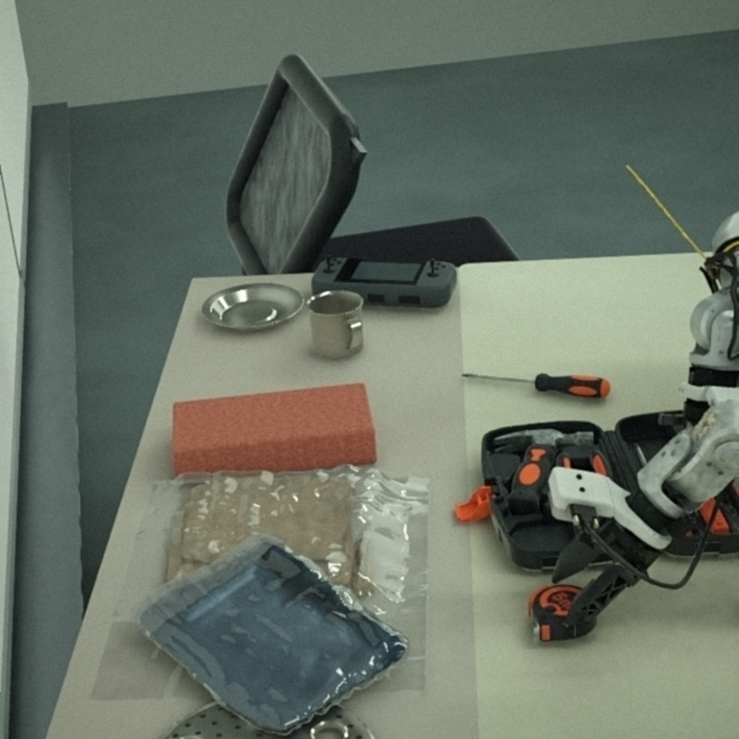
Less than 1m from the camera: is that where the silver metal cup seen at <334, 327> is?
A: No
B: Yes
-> A: No
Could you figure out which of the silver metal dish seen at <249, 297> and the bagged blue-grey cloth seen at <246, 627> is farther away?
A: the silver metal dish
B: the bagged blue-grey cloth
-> A: the silver metal dish
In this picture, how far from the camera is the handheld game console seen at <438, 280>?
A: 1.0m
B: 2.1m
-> B: 2.1m
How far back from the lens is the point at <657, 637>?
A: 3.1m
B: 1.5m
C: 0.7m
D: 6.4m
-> B: 1.5m
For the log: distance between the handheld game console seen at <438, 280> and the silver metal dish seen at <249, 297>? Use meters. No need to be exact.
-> 0.3m
